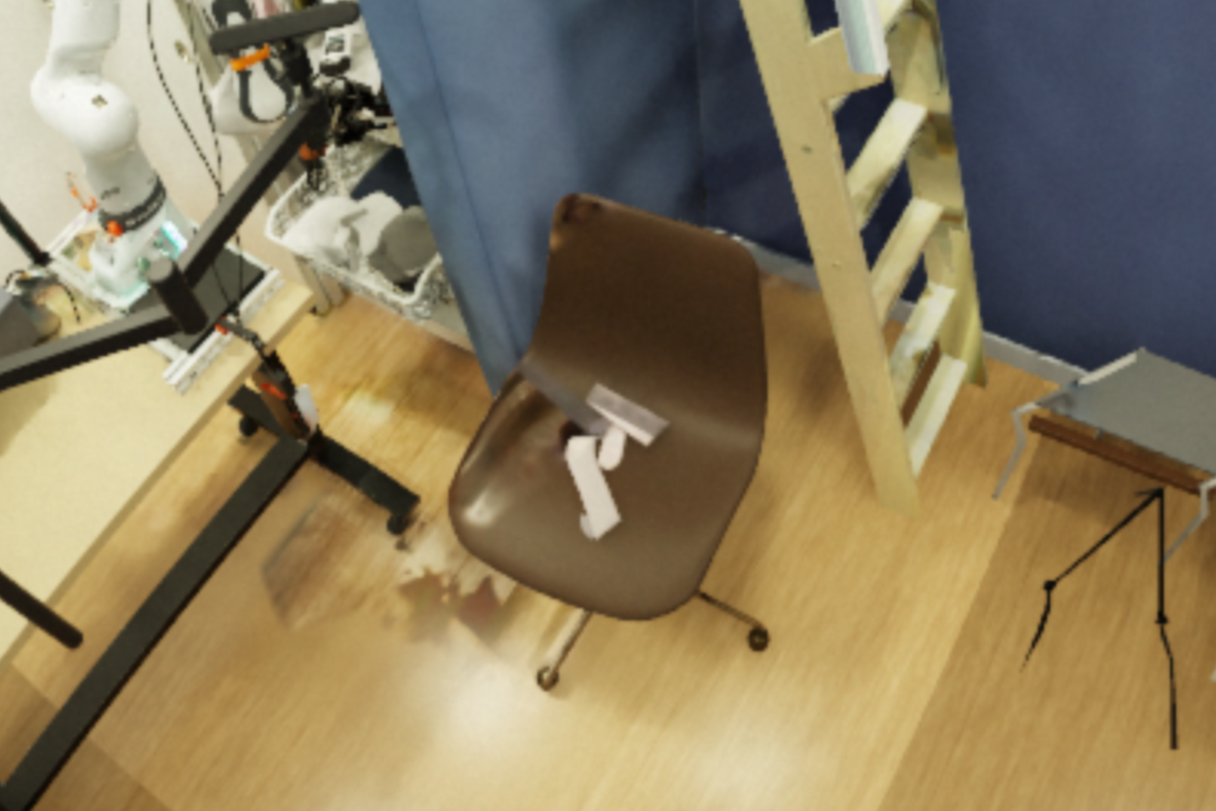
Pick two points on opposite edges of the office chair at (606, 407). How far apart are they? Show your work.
Physical size ≈ 72.7 cm
Opposite edges: (605, 200), (609, 617)
Size in pixels = √((609 − 605)² + (617 − 200)²) = 417 px
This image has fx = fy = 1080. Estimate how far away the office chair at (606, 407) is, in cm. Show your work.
Distance = focal length × physical size ÷ size in pixels = 1080 × 72.7 ÷ 417 = 188.3 cm
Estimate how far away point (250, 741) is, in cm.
203.9
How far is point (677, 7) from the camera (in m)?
2.178
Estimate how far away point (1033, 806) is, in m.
1.979
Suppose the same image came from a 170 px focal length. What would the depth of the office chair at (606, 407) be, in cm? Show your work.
Distance = focal length × physical size ÷ size in pixels = 170 × 72.7 ÷ 417 = 29.6 cm
